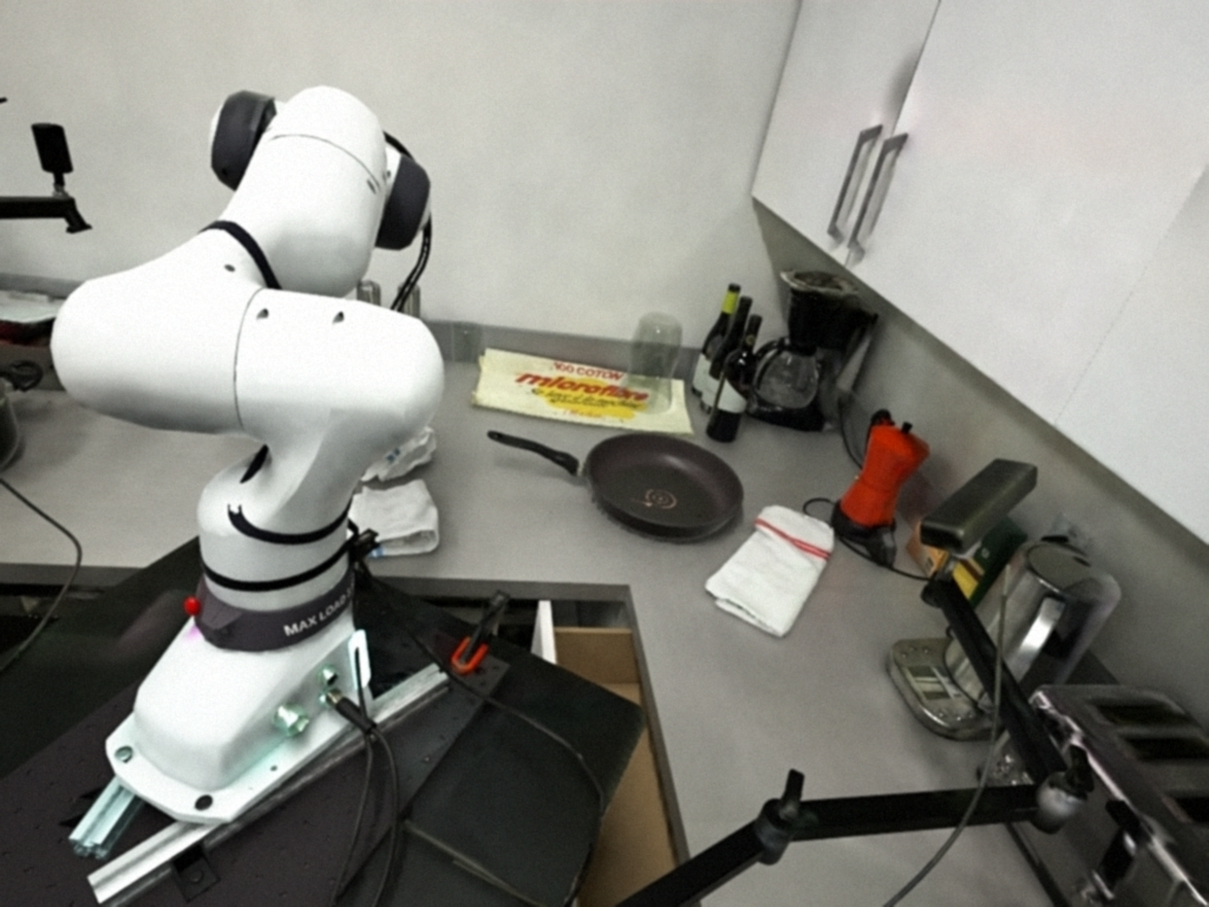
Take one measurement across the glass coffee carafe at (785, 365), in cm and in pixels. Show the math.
True span ≈ 17.7 cm
Endpoints: (785, 335), (785, 407)
Span in the image = 407 − 335 = 72 px
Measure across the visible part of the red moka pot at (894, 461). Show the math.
True span ≈ 21.3 cm
Endpoints: (853, 520), (907, 422)
Span in the image = √((907 − 853)² + (520 − 422)²) = 112 px
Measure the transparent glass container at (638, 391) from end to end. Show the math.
True span ≈ 23.7 cm
Endpoints: (641, 413), (659, 313)
Span in the image = √((659 − 641)² + (413 − 313)²) = 102 px
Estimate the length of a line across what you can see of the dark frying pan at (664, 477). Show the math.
True span ≈ 49.1 cm
Endpoints: (496, 431), (736, 511)
Span in the image = √((736 − 496)² + (511 − 431)²) = 253 px
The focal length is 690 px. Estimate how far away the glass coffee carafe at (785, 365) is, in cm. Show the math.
Depth = focal length × true span ÷ span in the image = 690 × 17.7 ÷ 72 = 169.6 cm
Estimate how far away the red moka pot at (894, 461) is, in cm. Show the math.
Depth = focal length × true span ÷ span in the image = 690 × 21.3 ÷ 112 = 131.2 cm
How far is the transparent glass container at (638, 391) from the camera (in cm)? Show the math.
Depth = focal length × true span ÷ span in the image = 690 × 23.7 ÷ 102 = 160.3 cm
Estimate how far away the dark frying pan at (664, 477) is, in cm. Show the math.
Depth = focal length × true span ÷ span in the image = 690 × 49.1 ÷ 253 = 133.9 cm
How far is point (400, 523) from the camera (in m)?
1.122
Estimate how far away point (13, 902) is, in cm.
51.4
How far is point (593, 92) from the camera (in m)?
1.453
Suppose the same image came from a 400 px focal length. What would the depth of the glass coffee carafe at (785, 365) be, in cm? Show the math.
Depth = focal length × true span ÷ span in the image = 400 × 17.7 ÷ 72 = 98.3 cm
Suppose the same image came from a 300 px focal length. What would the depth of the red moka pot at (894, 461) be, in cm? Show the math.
Depth = focal length × true span ÷ span in the image = 300 × 21.3 ÷ 112 = 57.1 cm
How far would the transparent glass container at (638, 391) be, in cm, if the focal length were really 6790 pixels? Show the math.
Depth = focal length × true span ÷ span in the image = 6790 × 23.7 ÷ 102 = 1577.7 cm
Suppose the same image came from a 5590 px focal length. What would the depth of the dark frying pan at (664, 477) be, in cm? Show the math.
Depth = focal length × true span ÷ span in the image = 5590 × 49.1 ÷ 253 = 1084.9 cm
